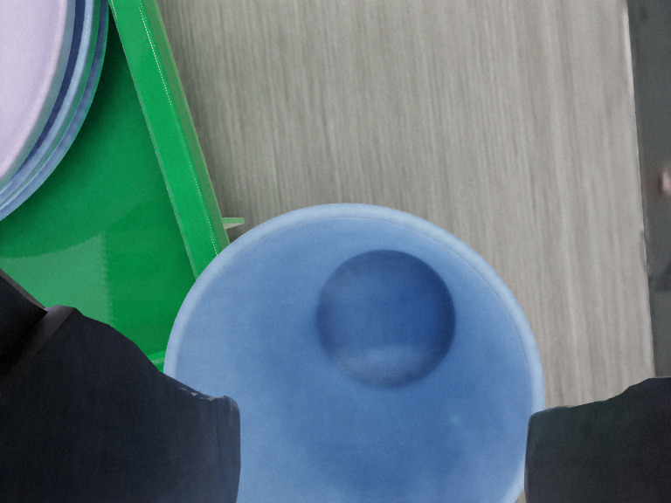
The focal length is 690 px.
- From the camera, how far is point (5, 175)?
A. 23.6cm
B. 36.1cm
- A
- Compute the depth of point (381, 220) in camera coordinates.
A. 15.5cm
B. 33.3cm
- A
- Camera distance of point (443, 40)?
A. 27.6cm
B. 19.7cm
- A
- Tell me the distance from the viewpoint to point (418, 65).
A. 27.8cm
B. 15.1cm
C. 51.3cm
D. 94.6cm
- A
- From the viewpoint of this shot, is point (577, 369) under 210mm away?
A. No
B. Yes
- A
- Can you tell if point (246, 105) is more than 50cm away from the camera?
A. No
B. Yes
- A
